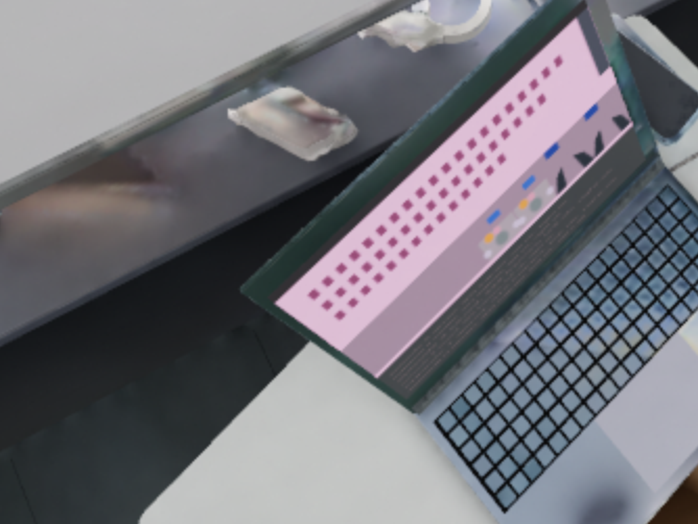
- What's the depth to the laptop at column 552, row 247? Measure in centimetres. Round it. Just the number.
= 65
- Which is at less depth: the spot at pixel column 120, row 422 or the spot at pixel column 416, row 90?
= spot at pixel column 416, row 90
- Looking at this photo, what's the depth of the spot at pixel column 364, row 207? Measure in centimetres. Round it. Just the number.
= 53
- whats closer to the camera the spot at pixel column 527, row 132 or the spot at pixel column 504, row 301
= spot at pixel column 527, row 132
